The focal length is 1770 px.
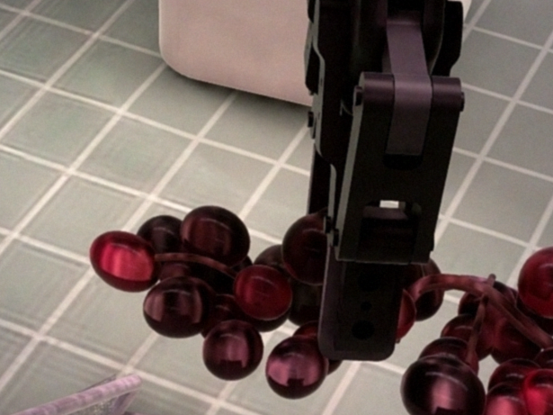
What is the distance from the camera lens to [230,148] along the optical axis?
785 mm

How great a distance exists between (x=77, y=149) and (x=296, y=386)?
0.297 m

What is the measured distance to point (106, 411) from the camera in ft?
2.116

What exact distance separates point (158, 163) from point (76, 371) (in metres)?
0.132

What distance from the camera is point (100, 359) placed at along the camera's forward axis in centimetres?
67.8

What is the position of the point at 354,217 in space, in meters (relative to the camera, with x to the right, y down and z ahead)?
(0.020, 0.003, 0.455)

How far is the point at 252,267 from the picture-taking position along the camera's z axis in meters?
0.522

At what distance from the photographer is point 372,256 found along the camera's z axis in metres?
0.465

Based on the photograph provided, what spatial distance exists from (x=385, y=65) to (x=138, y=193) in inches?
12.61

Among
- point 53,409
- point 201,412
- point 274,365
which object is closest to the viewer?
point 274,365

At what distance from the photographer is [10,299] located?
700mm

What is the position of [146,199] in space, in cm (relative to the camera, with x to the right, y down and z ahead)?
(-5.6, -0.3, 75.4)

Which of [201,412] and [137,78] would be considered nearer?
[201,412]

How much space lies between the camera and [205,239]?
53.1 centimetres

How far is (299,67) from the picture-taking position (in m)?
0.797

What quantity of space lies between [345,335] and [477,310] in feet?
0.147

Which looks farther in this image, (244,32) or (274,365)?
(244,32)
